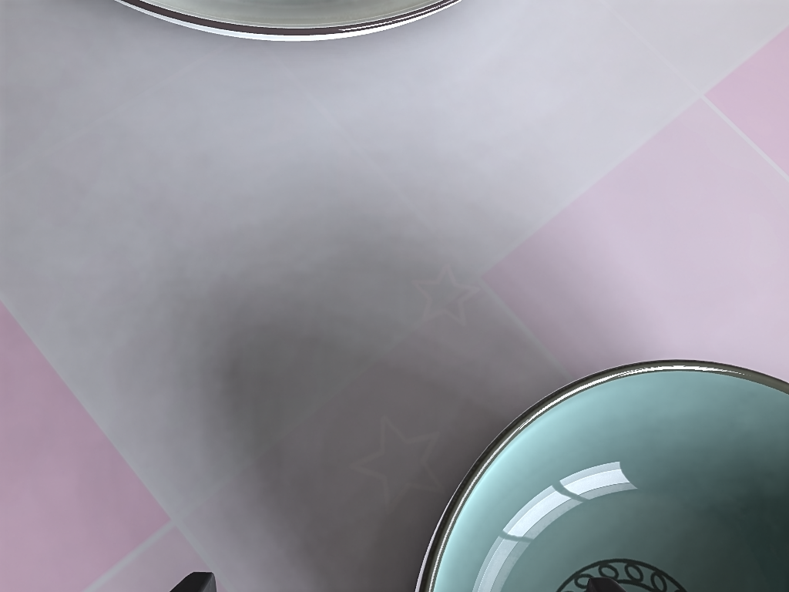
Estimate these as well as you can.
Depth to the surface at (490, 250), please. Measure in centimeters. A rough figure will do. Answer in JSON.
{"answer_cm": 22}
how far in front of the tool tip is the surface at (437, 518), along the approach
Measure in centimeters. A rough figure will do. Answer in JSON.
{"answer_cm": 8}
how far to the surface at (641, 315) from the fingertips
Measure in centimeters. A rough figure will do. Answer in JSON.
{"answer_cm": 14}
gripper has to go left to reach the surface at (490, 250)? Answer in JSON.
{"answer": false}
